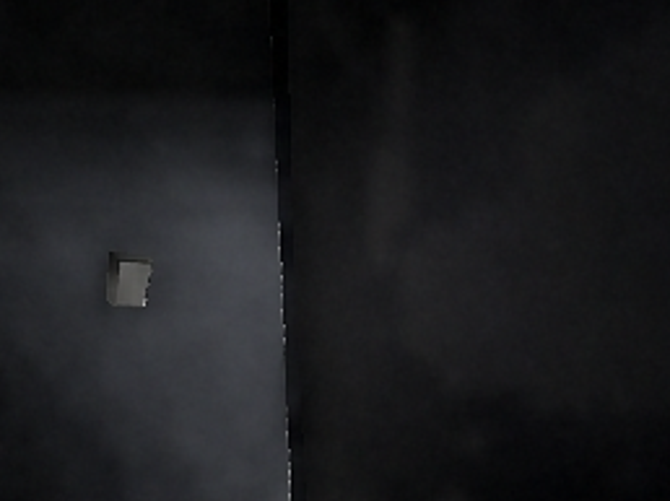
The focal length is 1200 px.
Q1. If you stretched a string from the surface at (x=460, y=494) straight to the surface at (x=577, y=499), how long would it be? A rough figure will do.
A1. 0.04 m

Q2. Estimate the camera's range to the surface at (x=577, y=499). A rough figure will do.
A2. 0.20 m

Q3. What's the distance between the surface at (x=666, y=221) and the surface at (x=331, y=281)? A rough figure will do.
A3. 0.12 m

Q4. What's the length of the vector from the surface at (x=185, y=406) to the surface at (x=42, y=247)? A rough figure will do.
A4. 0.06 m

Q5. For this image, determine the depth of the surface at (x=653, y=255). A rough figure will do.
A5. 0.18 m

Q6. Depth estimate for the surface at (x=460, y=494), please. A rough figure will do.
A6. 0.24 m

Q7. Say the depth of the surface at (x=331, y=281). A rough figure will do.
A7. 0.28 m

